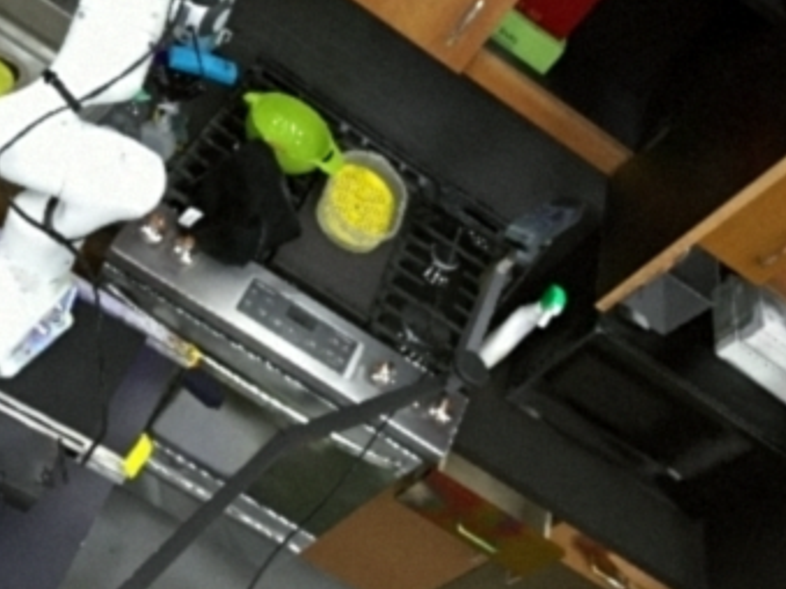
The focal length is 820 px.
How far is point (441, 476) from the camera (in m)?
1.67
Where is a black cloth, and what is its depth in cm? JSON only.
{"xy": [258, 221], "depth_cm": 149.7}
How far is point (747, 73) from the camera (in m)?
1.30
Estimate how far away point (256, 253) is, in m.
1.53
